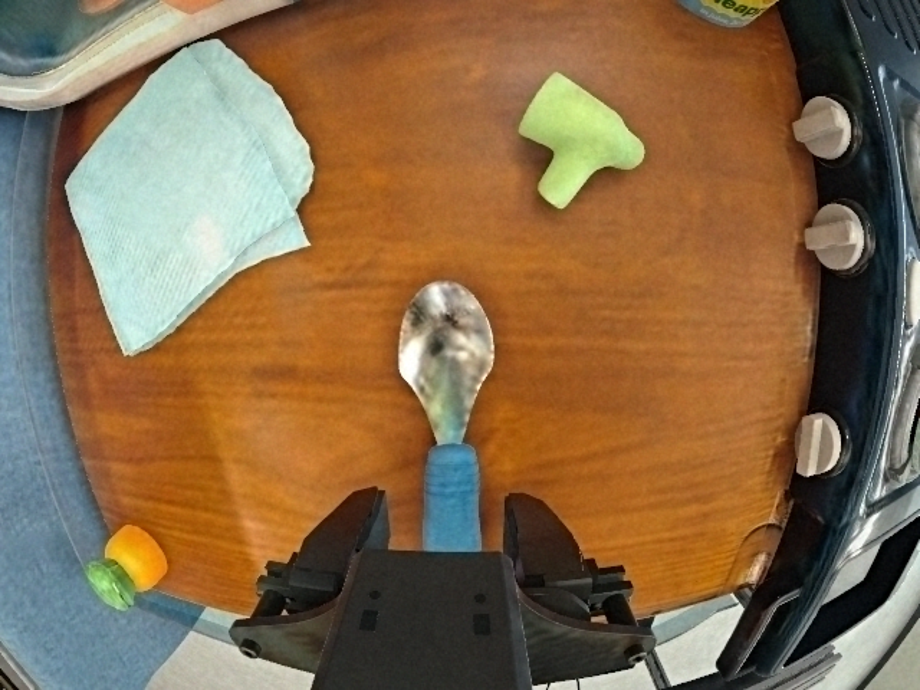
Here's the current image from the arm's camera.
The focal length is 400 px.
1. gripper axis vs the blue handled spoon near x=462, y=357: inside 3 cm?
no
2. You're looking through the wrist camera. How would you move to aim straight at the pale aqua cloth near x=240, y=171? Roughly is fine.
left: 7 cm, up: 12 cm
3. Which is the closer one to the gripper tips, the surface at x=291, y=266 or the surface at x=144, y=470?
the surface at x=291, y=266
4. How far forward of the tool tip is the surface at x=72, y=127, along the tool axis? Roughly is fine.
roughly 2 cm
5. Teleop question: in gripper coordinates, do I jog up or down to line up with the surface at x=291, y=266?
up
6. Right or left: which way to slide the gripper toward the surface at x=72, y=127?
left
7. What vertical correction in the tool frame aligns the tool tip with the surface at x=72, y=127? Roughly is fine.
up: 18 cm
